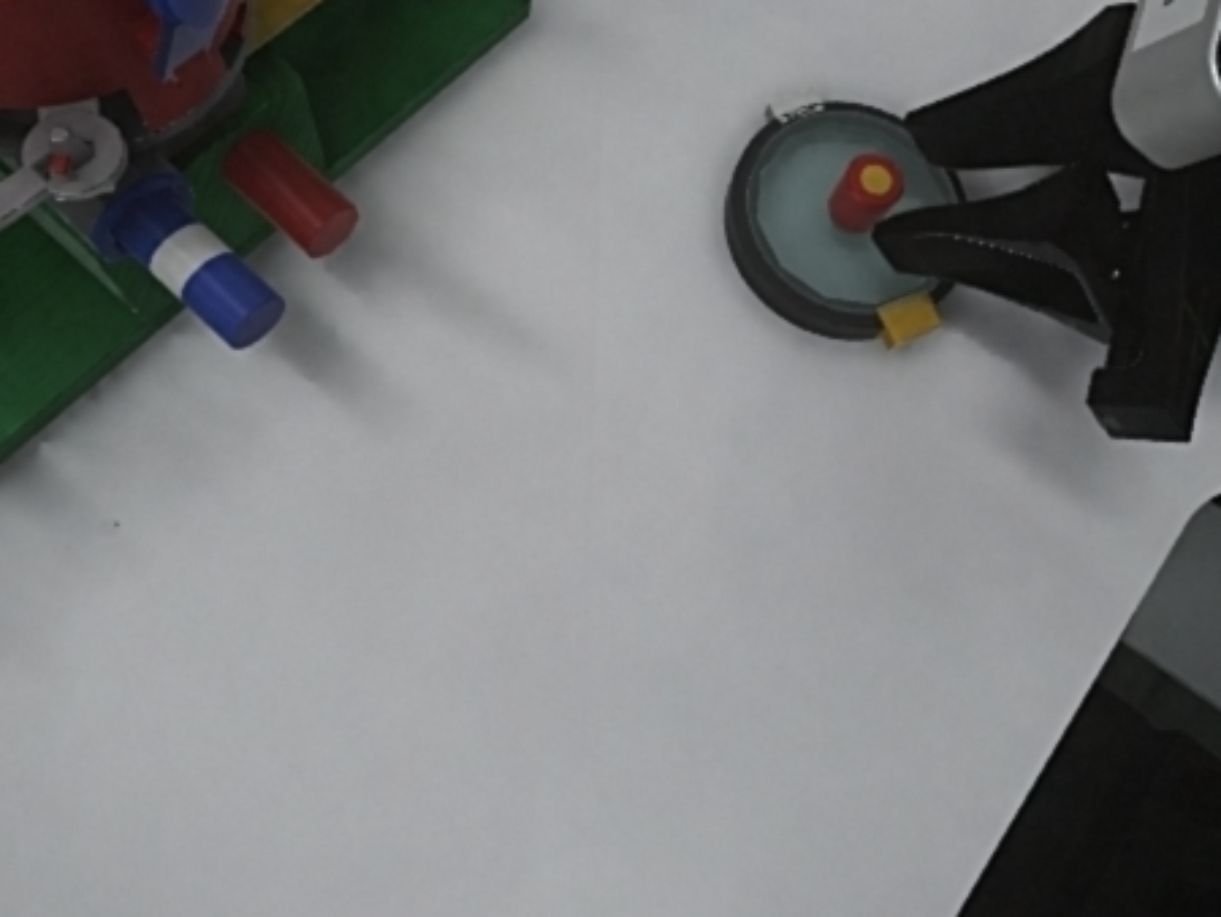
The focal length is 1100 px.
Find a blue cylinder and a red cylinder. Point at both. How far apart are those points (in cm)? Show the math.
Blue cylinder: at (221, 272), depth: about 24.7 cm
Red cylinder: at (313, 210), depth: about 28.3 cm
Difference in the image plane: about 2.1 cm
Depth difference = 28.3 - 24.7 = 3.6 cm
Straight-line distance = sqrt(difference in the image plane^2 + depth difference^2) = sqrt(2.1^2 + 3.6^2) = 4.2 cm
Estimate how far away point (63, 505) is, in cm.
30.4
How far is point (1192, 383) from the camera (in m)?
0.269
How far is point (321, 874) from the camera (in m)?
0.286
